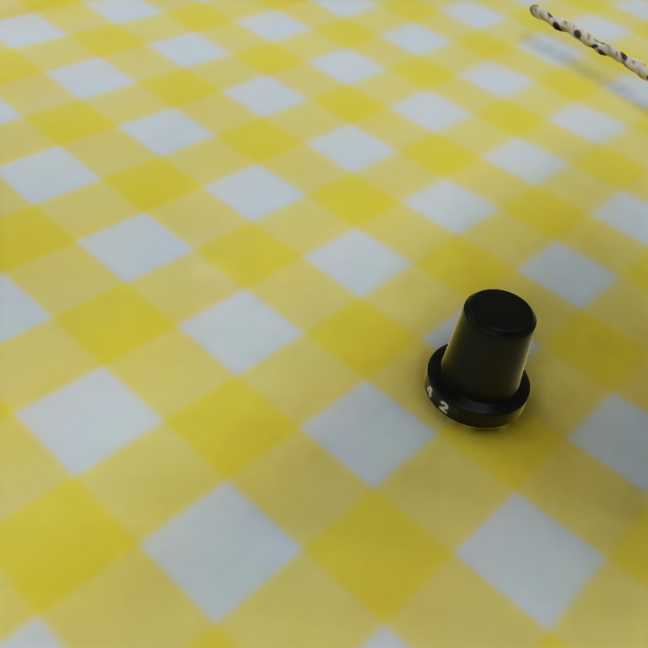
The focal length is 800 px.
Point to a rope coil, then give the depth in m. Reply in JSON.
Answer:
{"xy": [612, 51], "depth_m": 0.405}

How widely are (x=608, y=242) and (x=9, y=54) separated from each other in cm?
27.3

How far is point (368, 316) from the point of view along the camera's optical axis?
263 millimetres

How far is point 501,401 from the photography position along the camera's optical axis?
9.04 inches

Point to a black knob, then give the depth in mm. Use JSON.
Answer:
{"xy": [489, 380], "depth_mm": 223}

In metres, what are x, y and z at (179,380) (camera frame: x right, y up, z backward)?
(-0.042, -0.017, -0.233)

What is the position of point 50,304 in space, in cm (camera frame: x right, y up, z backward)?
(-8.6, 0.6, -25.0)

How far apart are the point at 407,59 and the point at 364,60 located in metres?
0.024

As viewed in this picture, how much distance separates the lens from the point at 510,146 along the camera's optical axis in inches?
14.05

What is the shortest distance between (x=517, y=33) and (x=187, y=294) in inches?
11.40

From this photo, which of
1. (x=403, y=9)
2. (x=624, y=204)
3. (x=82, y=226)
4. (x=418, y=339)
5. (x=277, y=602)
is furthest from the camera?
(x=403, y=9)

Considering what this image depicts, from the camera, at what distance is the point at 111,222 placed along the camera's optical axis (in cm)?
28.4

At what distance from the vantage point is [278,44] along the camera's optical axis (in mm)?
404

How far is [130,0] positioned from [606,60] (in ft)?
0.846

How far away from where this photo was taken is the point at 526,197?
0.327 meters

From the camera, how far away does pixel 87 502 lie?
0.200 m

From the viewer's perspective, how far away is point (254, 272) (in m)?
0.273

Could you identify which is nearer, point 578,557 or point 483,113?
point 578,557

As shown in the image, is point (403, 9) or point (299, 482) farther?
point (403, 9)
